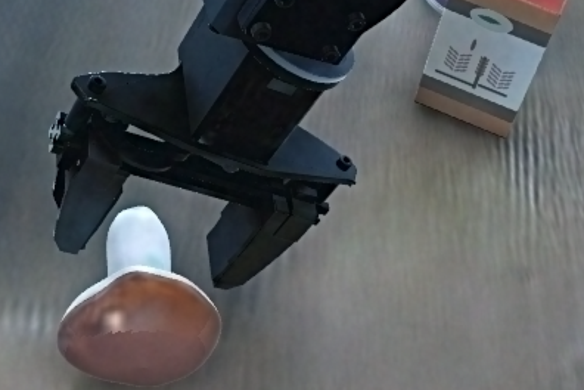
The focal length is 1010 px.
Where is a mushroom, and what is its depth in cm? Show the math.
Pixel: (168, 328)
Edge pixels: (100, 282), (216, 342)
Size in the image = sqrt((216 - 100)^2 + (342 - 282)^2) = 131 px
Real size: about 4.5 cm
Depth = focal length * real size / size in the image = 1010 * 4.5 / 131 = 34.7 cm
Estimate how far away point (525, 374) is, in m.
0.400
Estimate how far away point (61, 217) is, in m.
0.334
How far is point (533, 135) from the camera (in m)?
0.482
